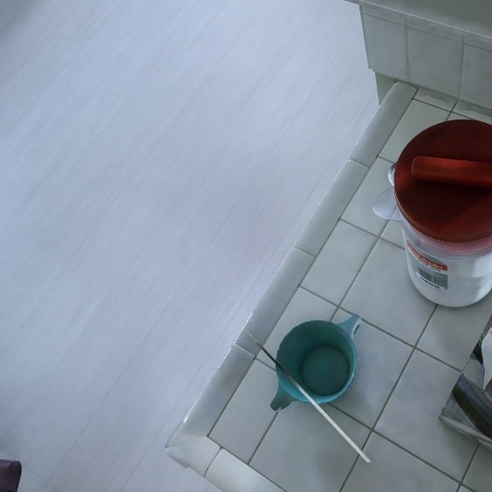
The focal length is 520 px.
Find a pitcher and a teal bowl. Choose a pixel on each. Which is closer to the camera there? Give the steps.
Pitcher: at (459, 276), depth ≈ 53.9 cm
Teal bowl: at (310, 353), depth ≈ 66.2 cm
Depths: 53.9 < 66.2
Closer: pitcher
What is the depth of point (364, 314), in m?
0.675
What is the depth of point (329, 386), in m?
0.642
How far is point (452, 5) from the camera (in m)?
0.203
